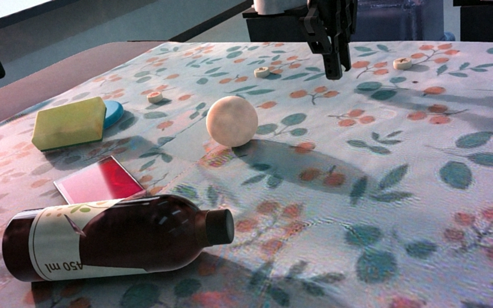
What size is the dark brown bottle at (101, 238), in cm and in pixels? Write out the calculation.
Actual size ≈ 17.4 cm
Edges: (1, 248), (205, 228)
Size in pixels = √((205 − 1)² + (248 − 228)²) = 205 px
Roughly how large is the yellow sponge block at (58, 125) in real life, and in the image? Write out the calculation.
Actual size ≈ 10.2 cm
Edges: (33, 131), (105, 117)
Size in pixels = √((105 − 33)² + (131 − 117)²) = 73 px
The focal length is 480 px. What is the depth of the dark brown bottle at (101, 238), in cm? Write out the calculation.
Distance from the camera = focal length × actual size ÷ size in pixels = 480 × 17.4 ÷ 205 = 40.7 cm
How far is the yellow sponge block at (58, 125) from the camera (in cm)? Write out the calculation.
Distance from the camera = focal length × actual size ÷ size in pixels = 480 × 10.2 ÷ 73 = 67.1 cm
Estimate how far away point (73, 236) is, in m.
0.392
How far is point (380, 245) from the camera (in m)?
0.386
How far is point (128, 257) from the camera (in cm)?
38.5
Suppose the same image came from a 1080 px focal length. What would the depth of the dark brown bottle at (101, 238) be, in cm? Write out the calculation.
Distance from the camera = focal length × actual size ÷ size in pixels = 1080 × 17.4 ÷ 205 = 91.7 cm
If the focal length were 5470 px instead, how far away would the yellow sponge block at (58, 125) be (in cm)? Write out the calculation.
Distance from the camera = focal length × actual size ÷ size in pixels = 5470 × 10.2 ÷ 73 = 764.3 cm
